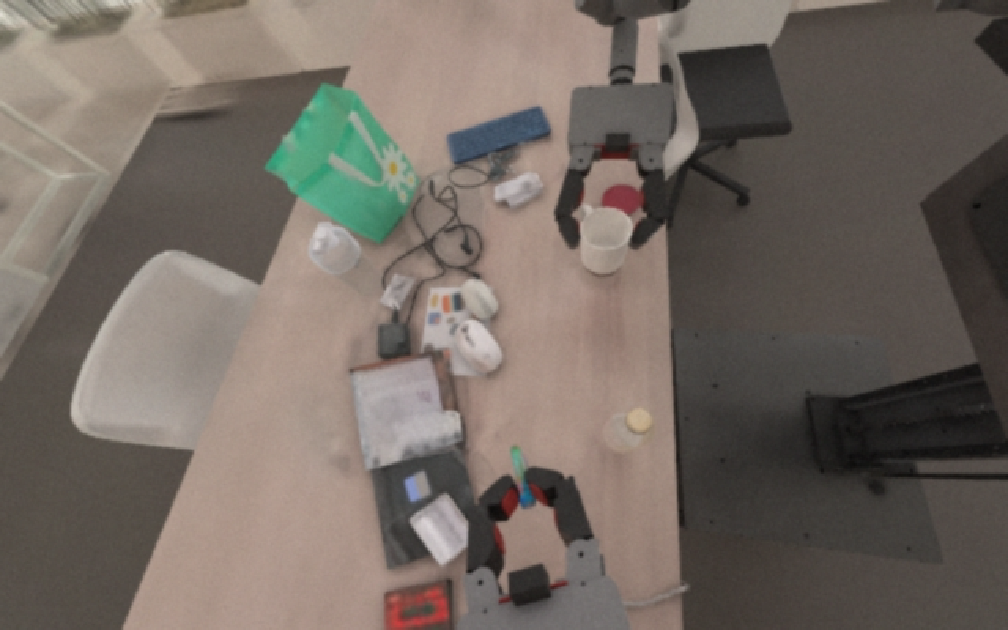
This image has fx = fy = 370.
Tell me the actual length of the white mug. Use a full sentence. The length of the white mug is about 0.126 metres.
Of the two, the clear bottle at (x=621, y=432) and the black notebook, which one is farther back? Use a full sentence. Of the clear bottle at (x=621, y=432) and the black notebook, the one sitting further away is the black notebook.
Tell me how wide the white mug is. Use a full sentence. The width across the white mug works out to 0.079 metres.
